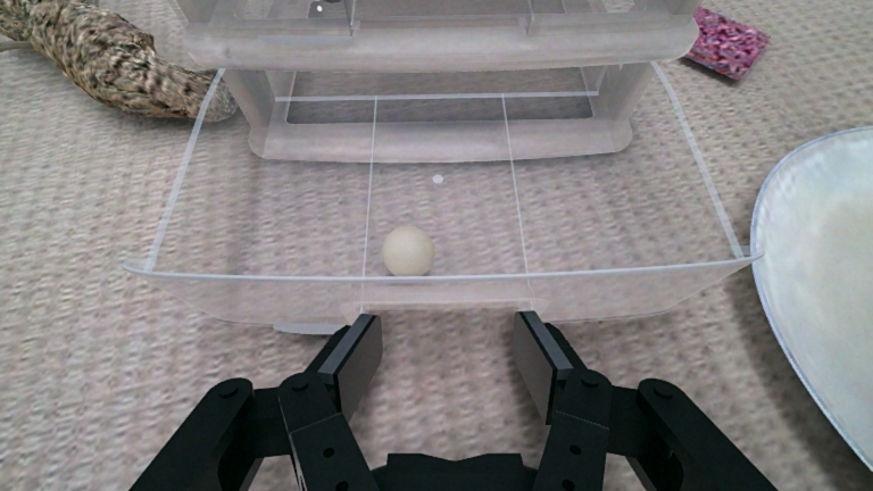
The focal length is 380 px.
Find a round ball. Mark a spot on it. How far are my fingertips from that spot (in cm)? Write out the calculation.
Where the fingertips would meet: at (446, 331), depth ≈ 15.3 cm
Round ball: at (415, 250), depth ≈ 15.4 cm
Ahead = object depth - fingertip depth = 15.4 - 15.3 = 0.1 cm
Right of the fingertips ≈ -1.3 cm
Down from the fingertips ≈ -3.2 cm
Distance = √(ahead² + right² + down²) = √(0.1² + (-1.3)² + (-3.2)²) = 3.5 cm
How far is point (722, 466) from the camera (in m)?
0.084
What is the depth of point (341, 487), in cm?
7.6
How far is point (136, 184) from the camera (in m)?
0.206
